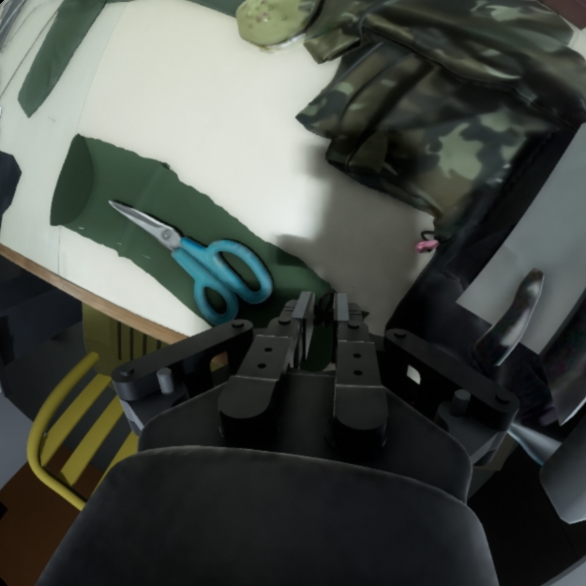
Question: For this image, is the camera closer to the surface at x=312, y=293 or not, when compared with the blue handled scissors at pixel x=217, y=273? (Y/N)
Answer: Y.

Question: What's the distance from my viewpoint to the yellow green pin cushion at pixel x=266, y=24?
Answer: Around 186mm.

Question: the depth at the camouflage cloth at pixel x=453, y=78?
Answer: Around 168mm.

